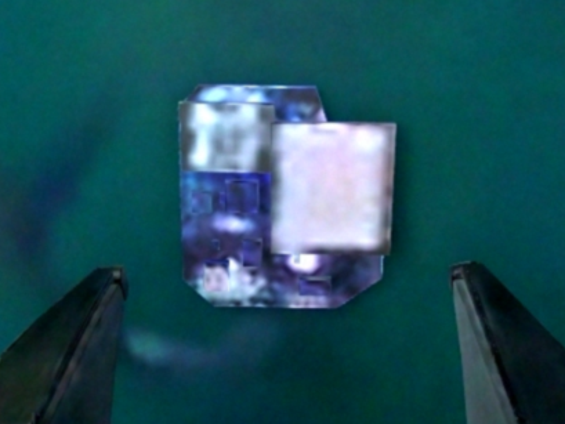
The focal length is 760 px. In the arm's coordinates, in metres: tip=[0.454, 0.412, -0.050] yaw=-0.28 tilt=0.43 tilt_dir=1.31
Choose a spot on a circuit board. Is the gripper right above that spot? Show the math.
Circuit board: at (246, 174)
Going straight down, the gripper lands at: (292, 226)
Gap right in the picture ≈ -0.007 m
Gap up in the picture ≈ 0.007 m
Picture right, in the arm's axes = (cos(yaw), sin(yaw)) = (cos(-0.28), sin(-0.28)) = (0.961, -0.276)
Picture up, in the arm's axes = (-sin(yaw), cos(yaw)) = (0.276, 0.961)
Move = gap right * picture right + gap up * picture up = -0.007 * (0.961, -0.276) + 0.007 * (0.276, 0.961) = (-0.005, 0.009) m
Goal = tip + move = (0.454, 0.412) + (-0.005, 0.009) = (0.449, 0.421) m
Distance to move = sqrt((-0.005)^2 + 0.009^2) = 0.010 m
Lined up (within 0.02 m)? 0.010 < 0.02, so yes
